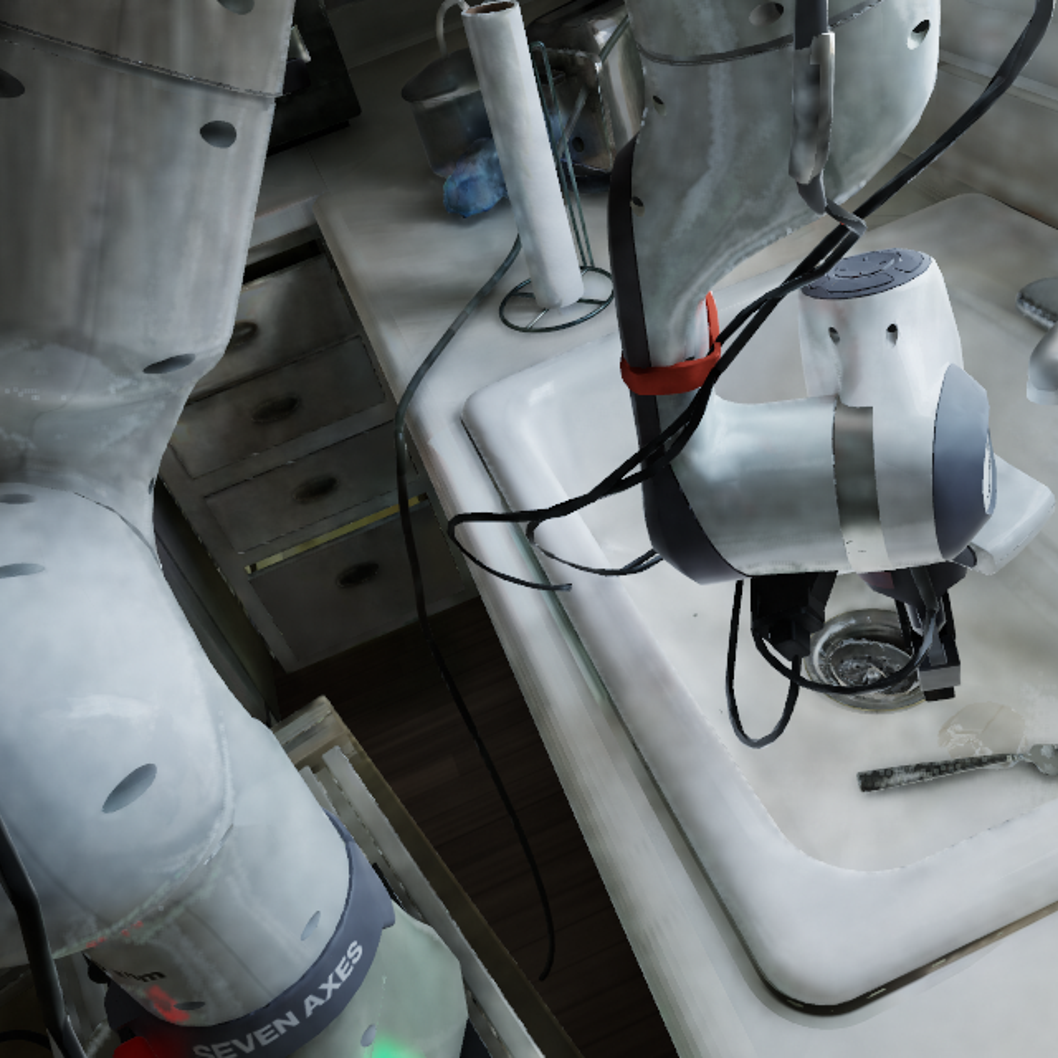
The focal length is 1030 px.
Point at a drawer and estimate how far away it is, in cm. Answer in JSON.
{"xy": [291, 407], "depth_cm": 164.7}
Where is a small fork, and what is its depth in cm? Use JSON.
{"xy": [888, 777], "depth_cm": 77.6}
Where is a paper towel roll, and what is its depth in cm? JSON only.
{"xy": [546, 227], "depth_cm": 99.8}
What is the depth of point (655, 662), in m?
0.658
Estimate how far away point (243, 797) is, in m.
0.376
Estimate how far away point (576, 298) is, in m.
1.053
